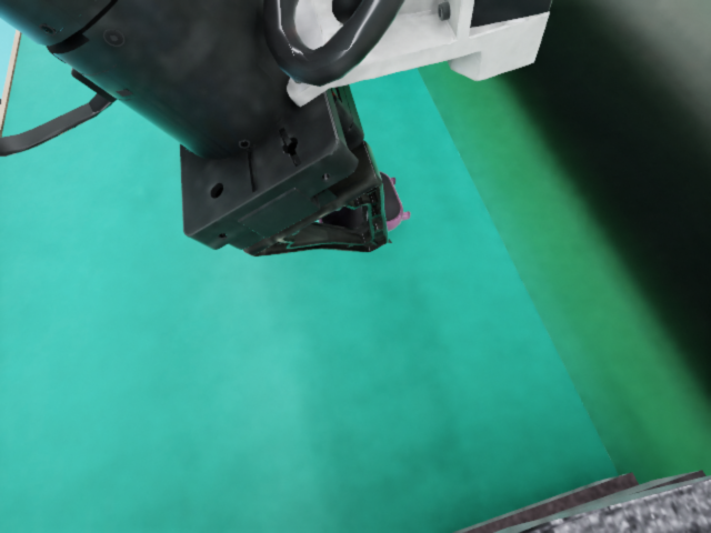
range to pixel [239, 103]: 143 millimeters.
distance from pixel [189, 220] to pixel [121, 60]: 54 millimeters.
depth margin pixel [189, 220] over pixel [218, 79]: 25 millimeters.
